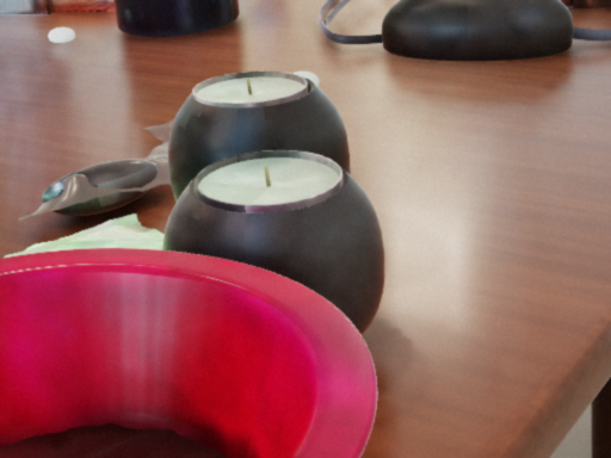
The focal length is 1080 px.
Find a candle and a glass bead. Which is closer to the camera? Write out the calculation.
Candle: at (275, 93), depth ≈ 37.3 cm
Glass bead: at (53, 35), depth ≈ 71.5 cm
Depths: 37.3 < 71.5
Answer: candle
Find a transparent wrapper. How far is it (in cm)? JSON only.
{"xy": [97, 197], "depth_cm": 42.2}
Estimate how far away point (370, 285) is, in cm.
30.1
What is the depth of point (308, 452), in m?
0.20
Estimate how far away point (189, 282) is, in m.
0.27
